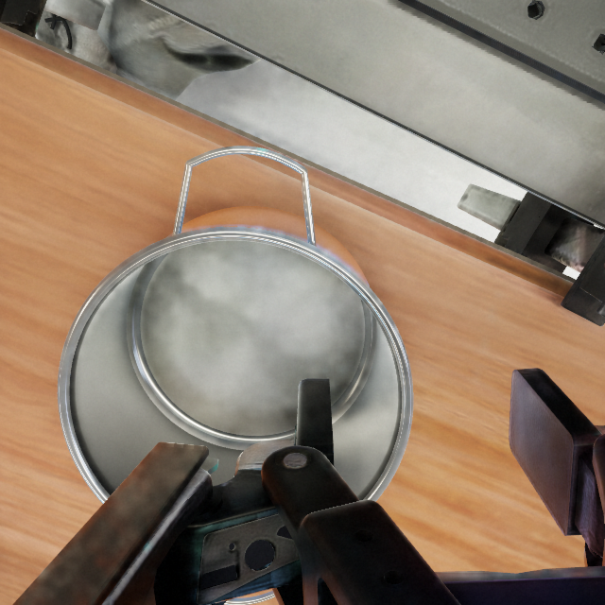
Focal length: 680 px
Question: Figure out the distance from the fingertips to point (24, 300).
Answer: 15.3 cm

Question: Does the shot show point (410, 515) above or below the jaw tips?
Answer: Below

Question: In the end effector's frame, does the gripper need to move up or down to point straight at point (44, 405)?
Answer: Down

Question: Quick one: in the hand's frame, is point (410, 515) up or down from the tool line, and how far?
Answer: Down: 8.6 cm

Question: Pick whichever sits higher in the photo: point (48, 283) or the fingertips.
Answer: Point (48, 283)

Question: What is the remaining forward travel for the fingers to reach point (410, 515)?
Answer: 8.0 cm

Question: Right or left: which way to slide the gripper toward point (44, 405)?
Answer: Left

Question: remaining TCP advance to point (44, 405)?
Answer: 8.1 cm

